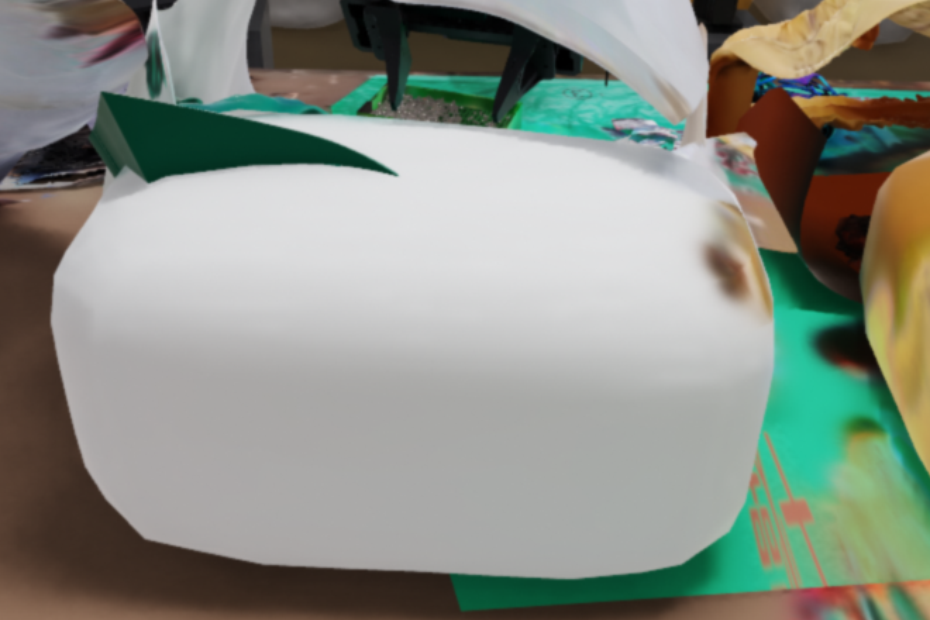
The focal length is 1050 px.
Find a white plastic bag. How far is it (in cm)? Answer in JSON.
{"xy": [596, 289], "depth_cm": 44.9}
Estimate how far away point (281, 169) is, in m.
0.491
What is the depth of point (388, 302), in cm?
43.7
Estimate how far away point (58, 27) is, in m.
0.506
